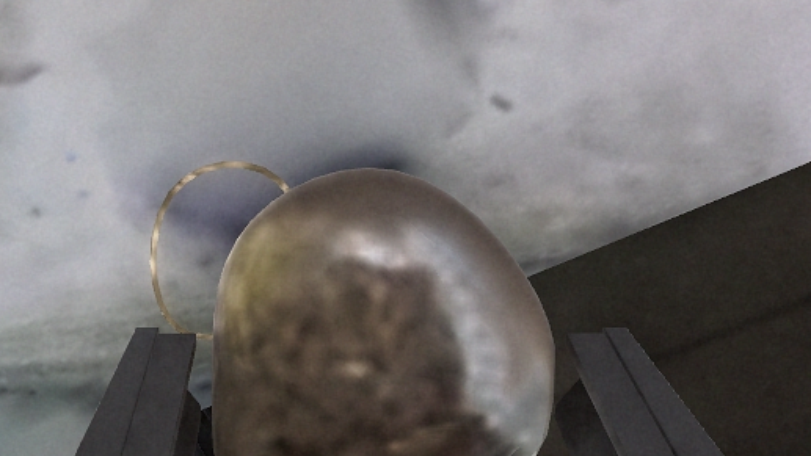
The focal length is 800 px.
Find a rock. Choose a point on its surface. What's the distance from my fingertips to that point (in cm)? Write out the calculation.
Where the fingertips would meet: at (375, 342), depth ~ 17.6 cm
Rock: at (463, 373), depth ~ 14.2 cm
Forward = object depth - fingertip depth = 14.2 - 17.6 = -3.4 cm
Right of the fingertips ~ 1.3 cm
Down from the fingertips ~ -0.2 cm
Total distance = sqrt(forward**2 + right**2 + down**2) = sqrt((-3.4)**2 + 1.3**2 + (-0.2)**2) = 3.6 cm
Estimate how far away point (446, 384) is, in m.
0.143
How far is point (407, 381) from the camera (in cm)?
14.2
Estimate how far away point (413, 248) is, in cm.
14.2
